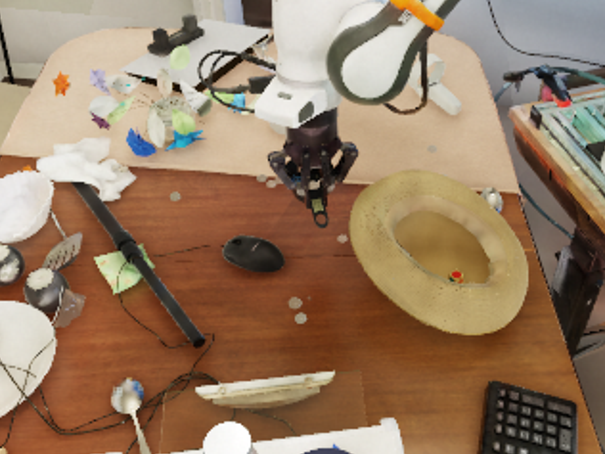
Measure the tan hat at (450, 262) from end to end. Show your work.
Actual size ≈ 31.4 cm
Edges: (372, 184), (509, 321)
Apparent size = √((509 - 372)² + (321 - 184)²) = 194 px
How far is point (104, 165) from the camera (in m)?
1.30
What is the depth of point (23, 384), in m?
0.97
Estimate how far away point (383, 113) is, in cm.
149.9
